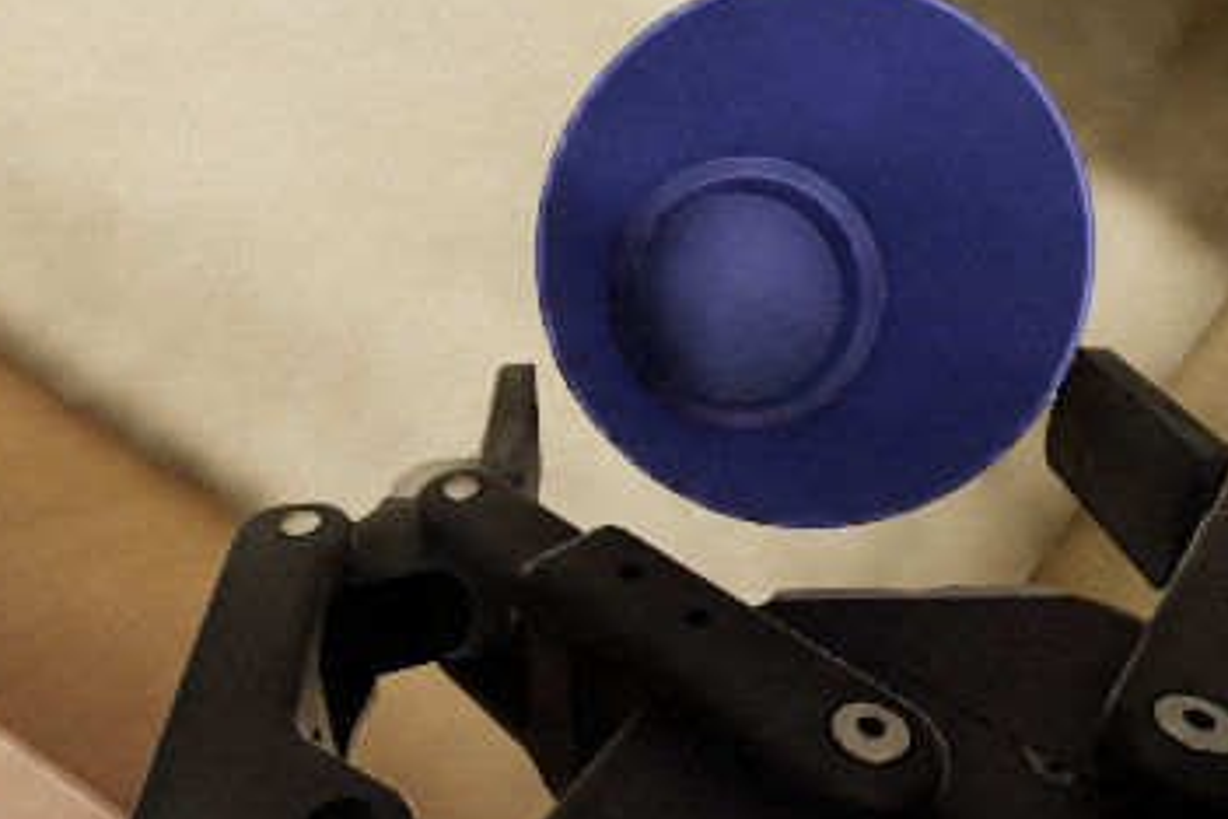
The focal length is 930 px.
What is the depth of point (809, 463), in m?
0.162
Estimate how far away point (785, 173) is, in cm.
18.9
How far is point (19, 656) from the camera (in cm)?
13.9
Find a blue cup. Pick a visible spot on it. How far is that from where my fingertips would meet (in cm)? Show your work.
Where the fingertips would meet: pixel (780, 372), depth ~ 17.0 cm
Blue cup: pixel (788, 152), depth ~ 18.5 cm
Ahead = object depth - fingertip depth = 18.5 - 17.0 = 1.5 cm
Right of the fingertips ~ 0.6 cm
Down from the fingertips ~ -4.4 cm
Straight-line distance = sqrt(ahead**2 + right**2 + down**2) = sqrt(1.5**2 + 0.6**2 + (-4.4)**2) = 4.7 cm
